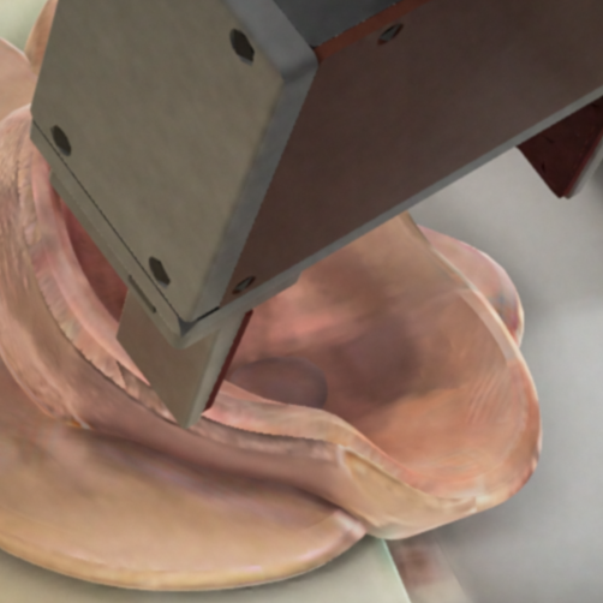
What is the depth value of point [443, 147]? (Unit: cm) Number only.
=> 47.8
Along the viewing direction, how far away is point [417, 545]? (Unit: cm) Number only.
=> 65.9
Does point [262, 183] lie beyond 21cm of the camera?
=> yes
